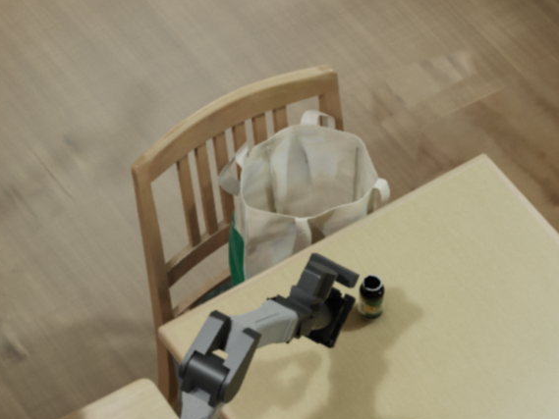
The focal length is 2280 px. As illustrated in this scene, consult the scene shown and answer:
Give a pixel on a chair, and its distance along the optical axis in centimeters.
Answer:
(296, 90), 449.7 centimeters

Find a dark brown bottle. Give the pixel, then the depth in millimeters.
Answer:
(365, 299), 4206 millimeters

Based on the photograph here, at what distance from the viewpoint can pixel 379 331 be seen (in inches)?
166.88

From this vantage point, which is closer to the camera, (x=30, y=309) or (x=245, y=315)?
(x=245, y=315)

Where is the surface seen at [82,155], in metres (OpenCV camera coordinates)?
(-0.473, -0.130, 5.472)

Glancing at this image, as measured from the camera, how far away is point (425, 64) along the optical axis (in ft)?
18.544

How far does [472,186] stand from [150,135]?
1.272 metres

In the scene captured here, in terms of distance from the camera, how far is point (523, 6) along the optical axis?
5771 mm

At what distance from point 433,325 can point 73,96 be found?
1.630 meters

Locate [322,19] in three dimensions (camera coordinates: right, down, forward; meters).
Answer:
(0.109, -0.479, 5.742)

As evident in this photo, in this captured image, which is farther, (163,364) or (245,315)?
(163,364)

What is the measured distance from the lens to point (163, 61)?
5655mm

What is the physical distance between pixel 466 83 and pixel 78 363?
122.9 centimetres

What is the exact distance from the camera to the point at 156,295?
15.070ft

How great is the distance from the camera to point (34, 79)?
561.6 cm

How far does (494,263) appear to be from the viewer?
433.4 centimetres

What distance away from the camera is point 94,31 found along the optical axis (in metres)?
5.713

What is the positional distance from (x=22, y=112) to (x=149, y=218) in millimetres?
1207

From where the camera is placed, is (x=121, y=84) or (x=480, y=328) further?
(x=121, y=84)
